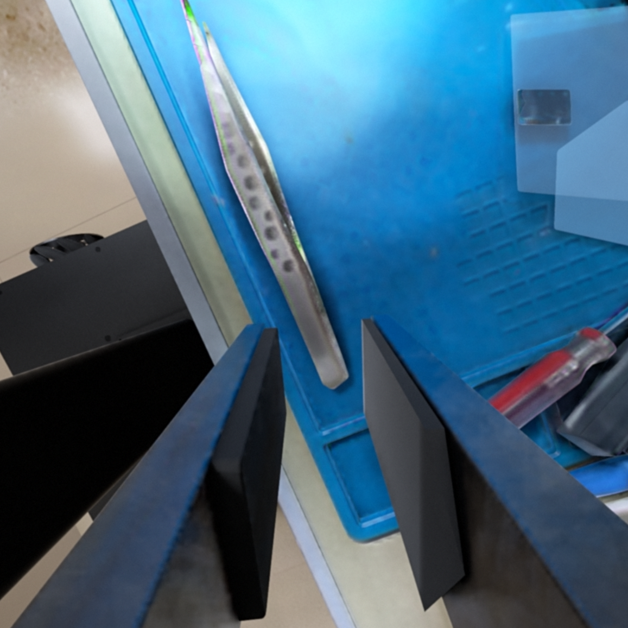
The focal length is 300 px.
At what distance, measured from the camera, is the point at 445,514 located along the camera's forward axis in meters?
0.030

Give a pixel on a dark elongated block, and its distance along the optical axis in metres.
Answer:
(616, 388), 0.101 metres

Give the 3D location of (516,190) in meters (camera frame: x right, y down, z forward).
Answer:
(0.075, -0.046, 0.109)

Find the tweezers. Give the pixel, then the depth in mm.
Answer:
[305,298], 107 mm

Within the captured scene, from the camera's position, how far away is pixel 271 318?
118mm

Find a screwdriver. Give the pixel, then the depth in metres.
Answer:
(541, 391), 0.100 metres

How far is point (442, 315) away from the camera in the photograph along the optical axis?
11.6 cm

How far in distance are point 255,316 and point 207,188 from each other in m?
0.049

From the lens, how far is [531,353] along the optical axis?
113 millimetres

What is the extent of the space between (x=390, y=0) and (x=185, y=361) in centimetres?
51.8

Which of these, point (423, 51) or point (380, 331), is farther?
point (423, 51)

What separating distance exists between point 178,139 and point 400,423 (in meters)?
0.117

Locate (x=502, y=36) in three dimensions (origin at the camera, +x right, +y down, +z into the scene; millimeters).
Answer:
(66, -97, 102)

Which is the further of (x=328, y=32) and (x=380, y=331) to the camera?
(x=328, y=32)

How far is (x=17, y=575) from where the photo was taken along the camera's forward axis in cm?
22.1

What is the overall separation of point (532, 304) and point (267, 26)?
0.457 feet

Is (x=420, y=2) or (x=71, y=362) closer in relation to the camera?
(x=420, y=2)

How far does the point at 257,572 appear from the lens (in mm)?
34

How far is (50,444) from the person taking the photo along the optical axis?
0.271m

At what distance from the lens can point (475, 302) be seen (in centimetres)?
11.5
